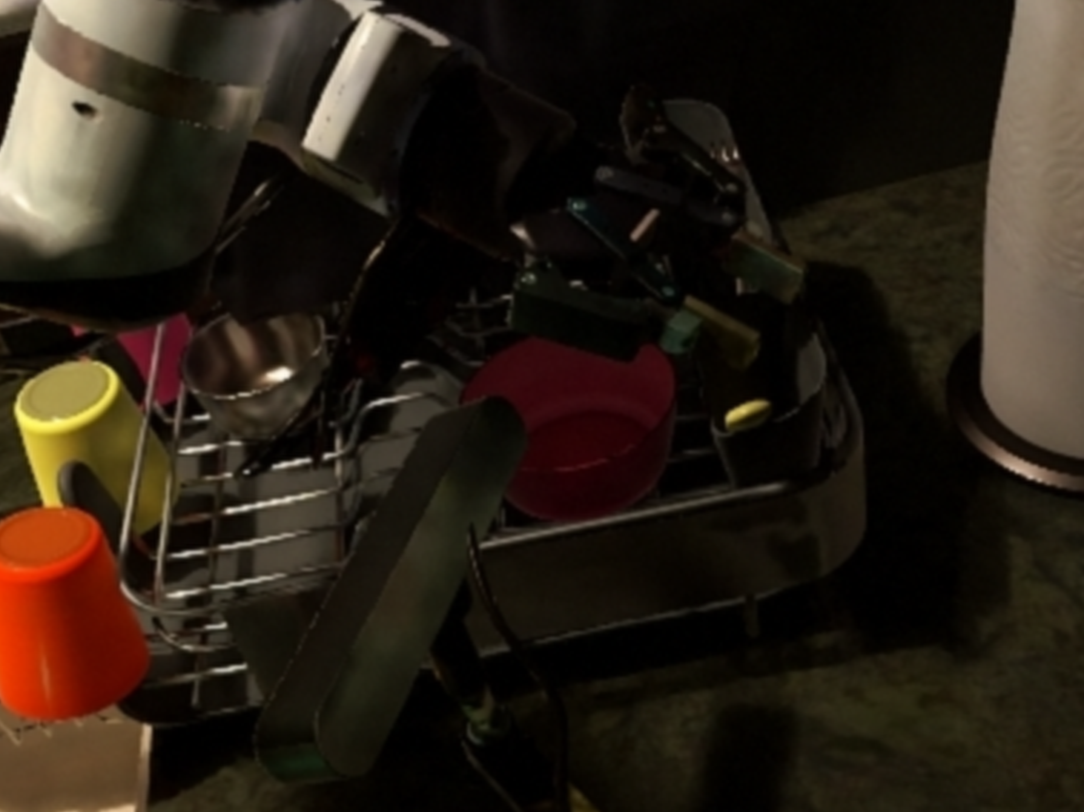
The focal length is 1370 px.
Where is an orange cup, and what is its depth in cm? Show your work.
Pixel: (38, 626)
Endpoints: (48, 508), (78, 717)
Size in pixels = sqrt((78 - 48)**2 + (717 - 508)**2) = 211 px
Real size ~ 10.3 cm
Depth = focal length * real size / size in pixels = 1370 * 10.3 / 211 = 66.9 cm
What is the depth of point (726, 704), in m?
0.695
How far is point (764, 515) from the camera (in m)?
0.636
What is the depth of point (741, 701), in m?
0.695
